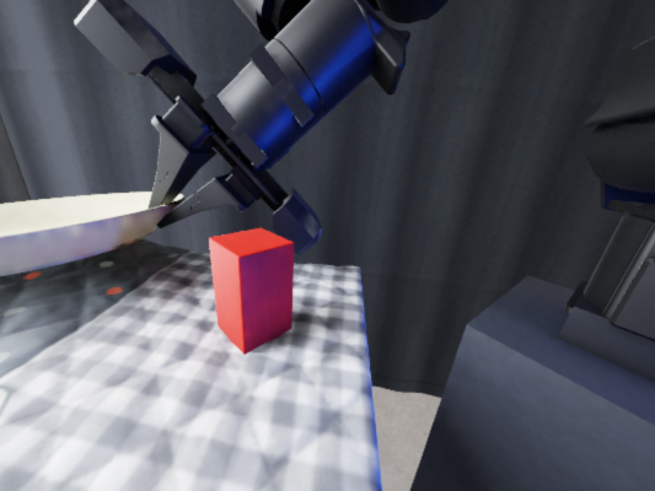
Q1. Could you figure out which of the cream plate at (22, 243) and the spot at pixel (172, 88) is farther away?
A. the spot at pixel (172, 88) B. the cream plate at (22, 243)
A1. A

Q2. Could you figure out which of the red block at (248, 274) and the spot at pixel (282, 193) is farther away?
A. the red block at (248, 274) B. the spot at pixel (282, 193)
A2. B

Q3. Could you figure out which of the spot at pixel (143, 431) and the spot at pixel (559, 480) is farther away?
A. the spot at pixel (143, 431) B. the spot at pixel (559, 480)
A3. B

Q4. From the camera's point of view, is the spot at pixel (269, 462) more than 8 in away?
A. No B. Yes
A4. A

